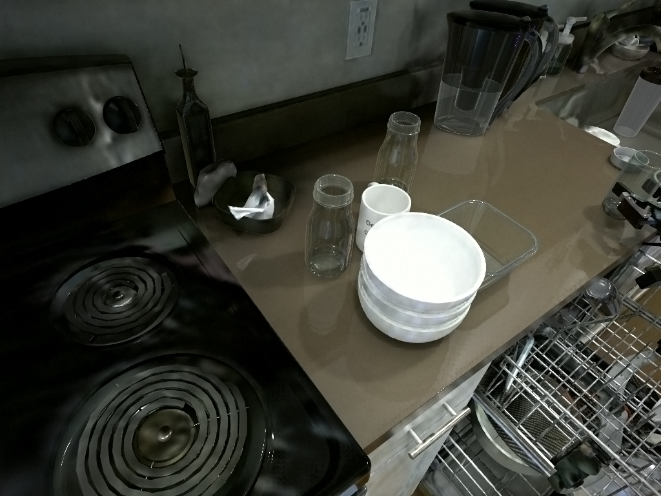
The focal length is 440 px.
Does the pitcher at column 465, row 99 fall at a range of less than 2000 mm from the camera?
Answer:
Yes
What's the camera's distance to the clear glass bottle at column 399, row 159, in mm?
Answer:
796
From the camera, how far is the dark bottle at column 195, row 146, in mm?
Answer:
800
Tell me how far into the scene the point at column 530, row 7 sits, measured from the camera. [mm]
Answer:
1001
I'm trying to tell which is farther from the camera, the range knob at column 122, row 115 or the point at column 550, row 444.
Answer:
point at column 550, row 444
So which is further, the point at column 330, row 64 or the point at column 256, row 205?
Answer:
point at column 330, row 64
